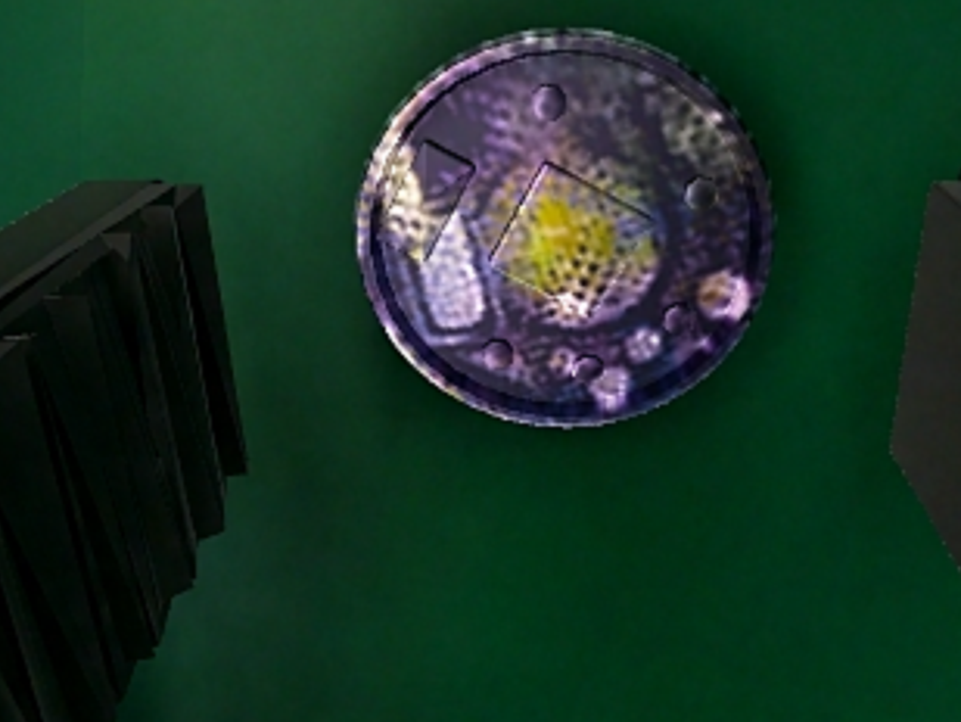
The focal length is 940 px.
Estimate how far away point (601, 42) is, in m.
0.09
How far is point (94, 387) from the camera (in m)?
0.06
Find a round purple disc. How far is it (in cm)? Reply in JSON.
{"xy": [595, 278], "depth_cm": 10.0}
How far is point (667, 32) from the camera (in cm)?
9.6
